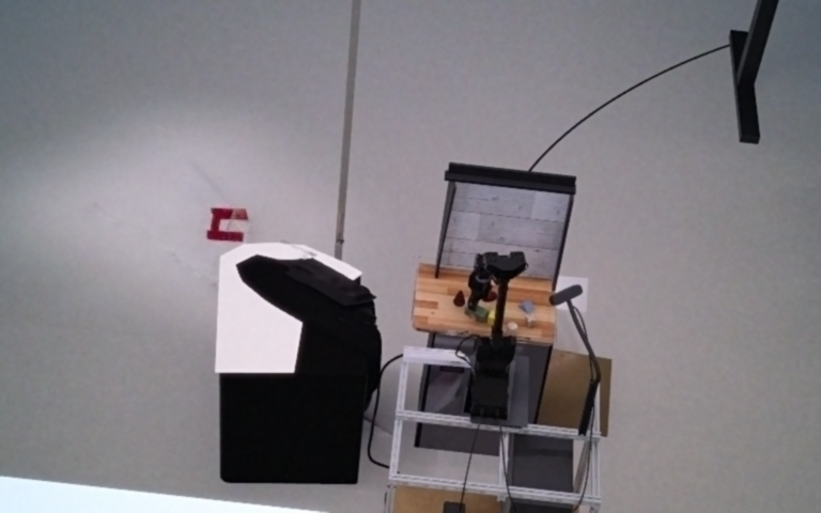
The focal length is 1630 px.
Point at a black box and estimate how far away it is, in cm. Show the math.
Pixel: (276, 388)
Edge pixels: (215, 361), (366, 361)
Size in pixels = 366 - 215 = 151 px
Actual size ≈ 41.0 cm
Distance from the camera = focal length · actual size / size in pixels = 1630 · 41.0 / 151 = 442.6 cm
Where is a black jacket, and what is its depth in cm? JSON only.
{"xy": [327, 293], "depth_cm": 456.7}
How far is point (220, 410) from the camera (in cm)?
452.2
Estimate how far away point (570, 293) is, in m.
4.115
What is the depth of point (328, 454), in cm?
465.9
